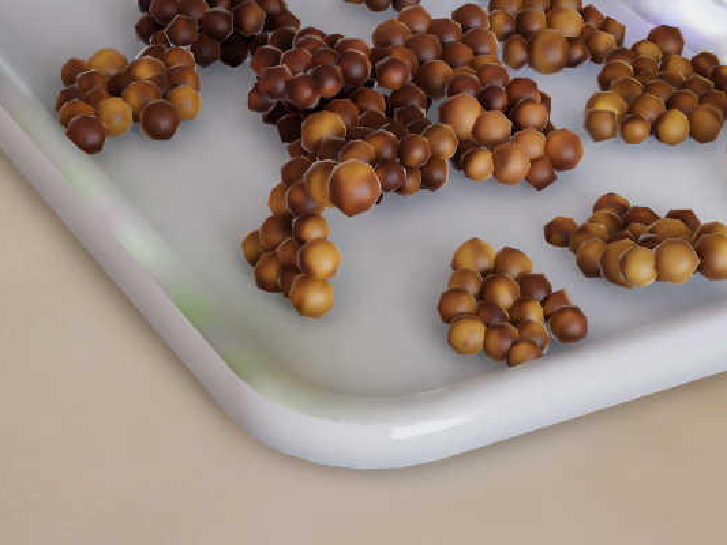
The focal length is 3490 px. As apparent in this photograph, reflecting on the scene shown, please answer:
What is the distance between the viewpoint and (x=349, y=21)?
0.642 metres

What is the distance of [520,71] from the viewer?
62.9cm

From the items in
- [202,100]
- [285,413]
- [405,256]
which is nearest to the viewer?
[285,413]

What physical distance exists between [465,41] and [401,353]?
0.084 metres

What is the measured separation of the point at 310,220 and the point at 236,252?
0.067 ft

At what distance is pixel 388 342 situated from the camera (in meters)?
0.558

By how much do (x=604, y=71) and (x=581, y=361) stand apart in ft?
0.284

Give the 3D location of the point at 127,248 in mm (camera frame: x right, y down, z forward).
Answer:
(-39, -4, 572)

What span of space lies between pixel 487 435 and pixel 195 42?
11.3 centimetres

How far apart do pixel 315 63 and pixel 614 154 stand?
5.4 cm

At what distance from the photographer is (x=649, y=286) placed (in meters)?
0.574

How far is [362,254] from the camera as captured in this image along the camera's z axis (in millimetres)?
579

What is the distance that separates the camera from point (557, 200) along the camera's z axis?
594 millimetres

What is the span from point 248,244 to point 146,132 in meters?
0.041

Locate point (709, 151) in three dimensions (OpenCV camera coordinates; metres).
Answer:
(0.060, -0.021, 0.609)

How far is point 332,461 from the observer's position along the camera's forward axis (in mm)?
539

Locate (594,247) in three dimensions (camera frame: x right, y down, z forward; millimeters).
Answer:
(38, -4, 573)

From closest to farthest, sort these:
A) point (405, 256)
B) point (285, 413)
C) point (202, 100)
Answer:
point (285, 413), point (405, 256), point (202, 100)

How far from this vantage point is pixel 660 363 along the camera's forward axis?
55.6 centimetres

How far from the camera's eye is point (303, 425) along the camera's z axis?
21.16 inches

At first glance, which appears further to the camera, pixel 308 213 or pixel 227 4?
pixel 227 4

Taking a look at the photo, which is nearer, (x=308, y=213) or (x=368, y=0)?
(x=308, y=213)

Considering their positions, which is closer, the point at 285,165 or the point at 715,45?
the point at 285,165
